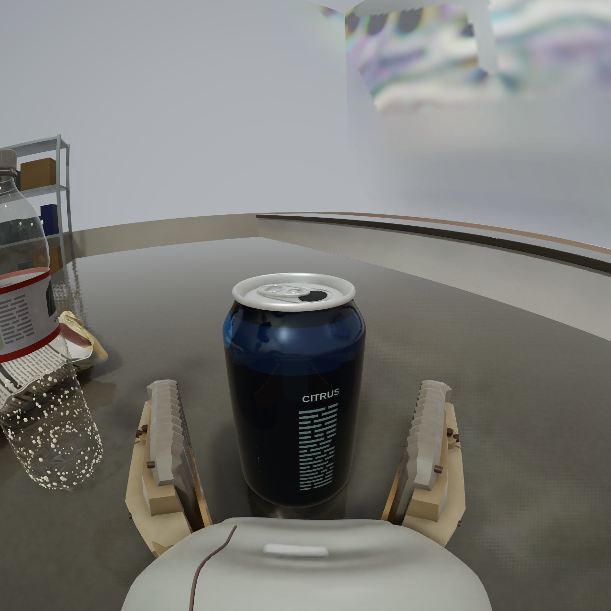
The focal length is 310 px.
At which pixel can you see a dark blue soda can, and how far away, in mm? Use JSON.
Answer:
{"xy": [272, 380], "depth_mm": 115}

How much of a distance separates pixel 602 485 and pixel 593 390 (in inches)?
5.94

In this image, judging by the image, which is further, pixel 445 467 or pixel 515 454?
pixel 515 454

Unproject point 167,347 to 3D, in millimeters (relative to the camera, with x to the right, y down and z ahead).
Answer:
(-168, 51, 349)

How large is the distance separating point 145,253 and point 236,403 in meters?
1.243

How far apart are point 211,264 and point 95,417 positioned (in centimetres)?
69.1

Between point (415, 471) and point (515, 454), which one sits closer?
point (415, 471)

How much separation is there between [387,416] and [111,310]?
0.485 meters

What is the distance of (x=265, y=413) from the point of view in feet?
0.400

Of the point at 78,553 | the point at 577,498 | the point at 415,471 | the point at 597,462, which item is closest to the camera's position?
the point at 415,471

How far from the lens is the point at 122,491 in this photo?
146mm

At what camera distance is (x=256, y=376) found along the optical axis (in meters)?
0.118

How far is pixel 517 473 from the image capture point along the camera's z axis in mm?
155

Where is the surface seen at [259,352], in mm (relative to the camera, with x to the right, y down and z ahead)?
(-17, 17, 114)

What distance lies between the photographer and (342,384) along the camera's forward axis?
0.405 feet

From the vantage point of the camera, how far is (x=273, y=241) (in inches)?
55.48

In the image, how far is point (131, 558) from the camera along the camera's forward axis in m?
0.104

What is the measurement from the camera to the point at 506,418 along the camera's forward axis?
21.3 centimetres
